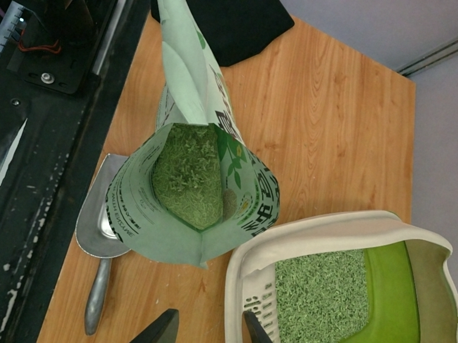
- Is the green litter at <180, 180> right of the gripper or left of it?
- left
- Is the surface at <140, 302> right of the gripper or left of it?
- left
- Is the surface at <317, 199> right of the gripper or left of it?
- right
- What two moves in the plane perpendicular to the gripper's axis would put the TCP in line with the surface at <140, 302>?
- left by 12.4 cm / down by 20.1 cm
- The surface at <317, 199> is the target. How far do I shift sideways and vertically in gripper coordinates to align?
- right by 19.6 cm / down by 12.3 cm
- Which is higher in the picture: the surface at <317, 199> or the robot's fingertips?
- the surface at <317, 199>
